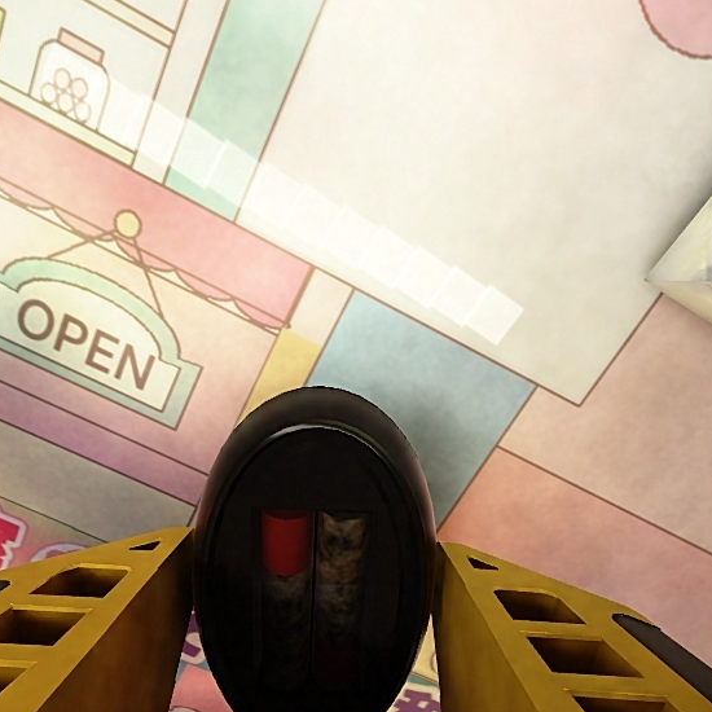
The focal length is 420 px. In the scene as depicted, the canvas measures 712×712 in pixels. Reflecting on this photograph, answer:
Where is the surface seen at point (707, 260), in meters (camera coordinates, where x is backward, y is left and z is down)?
(-0.107, -0.081, -0.020)

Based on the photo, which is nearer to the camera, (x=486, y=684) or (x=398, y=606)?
(x=486, y=684)

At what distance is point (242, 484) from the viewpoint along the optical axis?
0.069m

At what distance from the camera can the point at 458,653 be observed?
0.068 m

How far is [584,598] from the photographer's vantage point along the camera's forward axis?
0.067m

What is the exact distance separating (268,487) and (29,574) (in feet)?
0.129

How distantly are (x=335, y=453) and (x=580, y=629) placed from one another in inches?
1.67

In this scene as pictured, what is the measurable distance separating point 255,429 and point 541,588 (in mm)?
55

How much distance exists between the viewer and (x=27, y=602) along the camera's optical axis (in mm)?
51

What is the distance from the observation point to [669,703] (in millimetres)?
45

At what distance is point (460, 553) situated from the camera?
0.081 metres

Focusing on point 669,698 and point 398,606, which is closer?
point 669,698

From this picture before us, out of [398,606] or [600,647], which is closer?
[600,647]

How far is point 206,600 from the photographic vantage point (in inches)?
2.89

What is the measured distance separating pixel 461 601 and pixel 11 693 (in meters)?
0.062

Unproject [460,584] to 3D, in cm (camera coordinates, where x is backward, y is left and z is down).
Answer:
(-7.1, -1.8, 4.1)

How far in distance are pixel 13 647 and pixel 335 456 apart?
47 mm

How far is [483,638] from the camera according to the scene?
0.058 meters

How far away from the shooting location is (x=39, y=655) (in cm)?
4.2

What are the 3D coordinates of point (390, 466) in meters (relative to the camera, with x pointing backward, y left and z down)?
(-0.069, -0.005, 0.020)

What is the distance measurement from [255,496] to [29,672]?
0.036 meters
